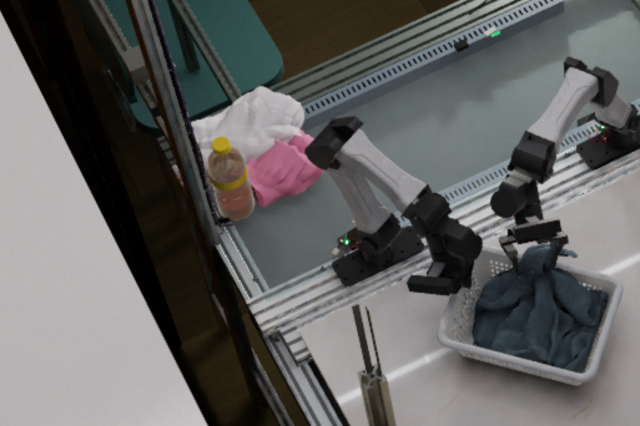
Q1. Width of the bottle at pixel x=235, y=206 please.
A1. Side to side, the width of the bottle at pixel x=235, y=206 is about 0.08 m.

